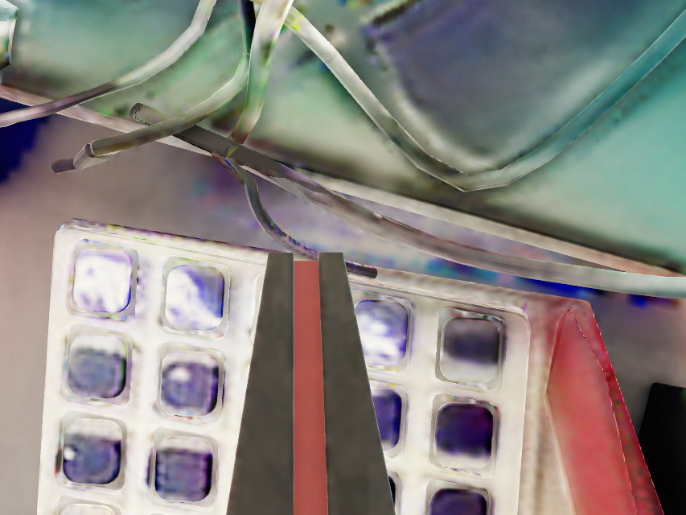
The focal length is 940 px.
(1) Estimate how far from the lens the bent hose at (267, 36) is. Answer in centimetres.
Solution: roughly 29 cm
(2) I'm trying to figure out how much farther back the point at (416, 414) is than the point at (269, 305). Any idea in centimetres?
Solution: roughly 50 cm
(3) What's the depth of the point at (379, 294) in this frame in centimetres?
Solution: roughly 66 cm
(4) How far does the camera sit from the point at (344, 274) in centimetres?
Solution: roughly 16 cm
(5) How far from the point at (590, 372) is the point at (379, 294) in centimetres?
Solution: roughly 16 cm
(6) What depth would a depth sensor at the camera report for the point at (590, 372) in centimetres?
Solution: roughly 67 cm
